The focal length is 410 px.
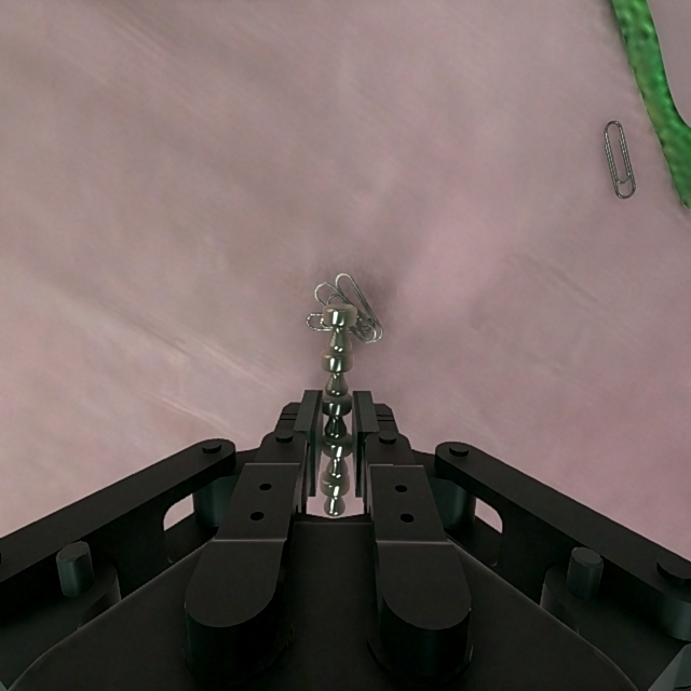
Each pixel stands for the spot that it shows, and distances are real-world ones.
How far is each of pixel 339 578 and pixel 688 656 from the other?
0.06 m

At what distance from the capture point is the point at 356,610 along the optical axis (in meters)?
0.06

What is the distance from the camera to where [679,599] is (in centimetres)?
6.4

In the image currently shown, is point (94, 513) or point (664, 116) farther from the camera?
point (664, 116)

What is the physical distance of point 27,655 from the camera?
0.06 meters

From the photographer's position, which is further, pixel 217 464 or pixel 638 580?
pixel 217 464

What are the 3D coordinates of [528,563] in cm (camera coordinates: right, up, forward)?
(3.8, -4.5, 8.7)

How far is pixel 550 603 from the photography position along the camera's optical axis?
75 millimetres

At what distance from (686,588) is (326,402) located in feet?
0.34

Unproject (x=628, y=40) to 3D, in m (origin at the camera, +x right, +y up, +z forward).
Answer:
(0.101, 0.108, 0.147)

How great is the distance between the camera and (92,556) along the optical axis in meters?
0.08

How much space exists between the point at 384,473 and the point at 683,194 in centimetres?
16.6

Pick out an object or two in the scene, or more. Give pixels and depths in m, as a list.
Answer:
- silver paper clip (612, 166): 0.160 m

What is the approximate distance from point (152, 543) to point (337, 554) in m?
0.04

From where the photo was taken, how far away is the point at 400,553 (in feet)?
0.21

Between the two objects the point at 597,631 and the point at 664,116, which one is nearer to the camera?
the point at 597,631

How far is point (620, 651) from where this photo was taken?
0.06 m

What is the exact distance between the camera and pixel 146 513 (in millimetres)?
87
